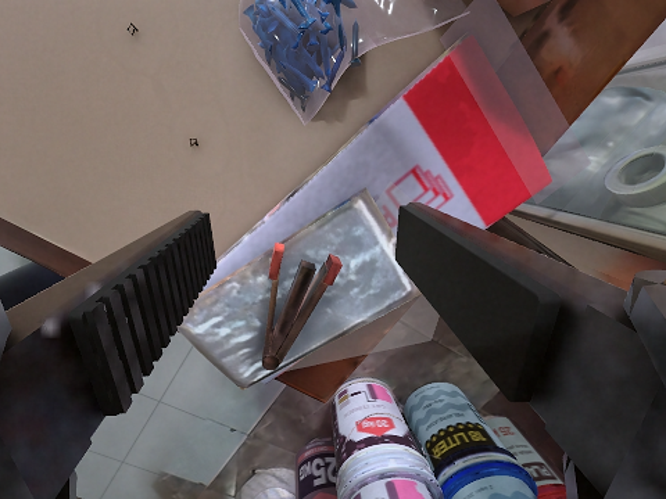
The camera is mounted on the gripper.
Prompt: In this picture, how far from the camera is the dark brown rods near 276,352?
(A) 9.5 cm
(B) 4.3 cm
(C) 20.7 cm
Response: C

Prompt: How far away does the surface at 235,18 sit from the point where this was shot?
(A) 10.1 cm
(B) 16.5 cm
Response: B

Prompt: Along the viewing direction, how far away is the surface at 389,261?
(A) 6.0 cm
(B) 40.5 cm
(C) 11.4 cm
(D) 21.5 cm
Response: D

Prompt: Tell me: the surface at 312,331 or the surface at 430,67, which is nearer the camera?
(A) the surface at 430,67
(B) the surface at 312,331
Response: A

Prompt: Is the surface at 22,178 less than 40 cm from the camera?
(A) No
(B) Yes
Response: B

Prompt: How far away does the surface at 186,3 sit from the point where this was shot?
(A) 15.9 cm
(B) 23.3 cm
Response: A

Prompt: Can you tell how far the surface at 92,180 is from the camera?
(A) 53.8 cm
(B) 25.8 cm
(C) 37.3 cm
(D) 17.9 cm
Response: D

